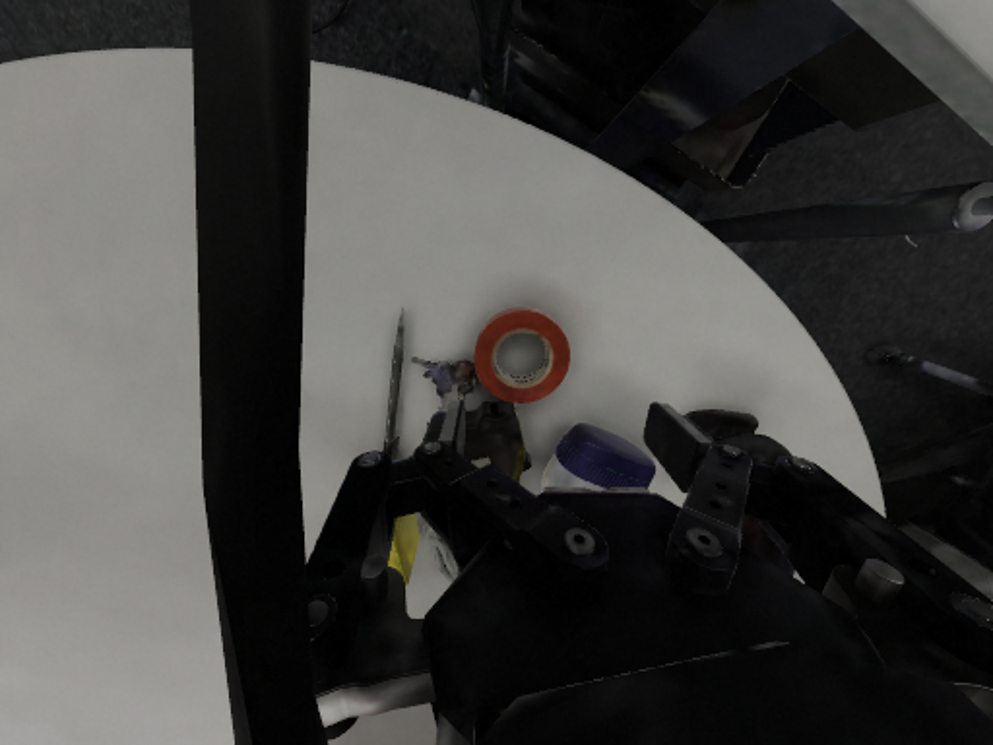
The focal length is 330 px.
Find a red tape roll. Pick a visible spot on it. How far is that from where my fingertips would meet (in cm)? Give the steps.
Where the fingertips would meet: pixel (552, 407), depth ≈ 16.8 cm
Red tape roll: pixel (520, 388), depth ≈ 23.3 cm
Ahead = object depth - fingertip depth = 23.3 - 16.8 = 6.5 cm
Right of the fingertips ≈ -1.1 cm
Down from the fingertips ≈ -0.6 cm
Distance = √(ahead² + right² + down²) = √(6.5² + (-1.1)² + (-0.6)²) = 6.6 cm
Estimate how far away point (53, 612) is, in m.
0.32
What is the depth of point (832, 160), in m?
0.83
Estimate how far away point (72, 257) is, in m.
0.22
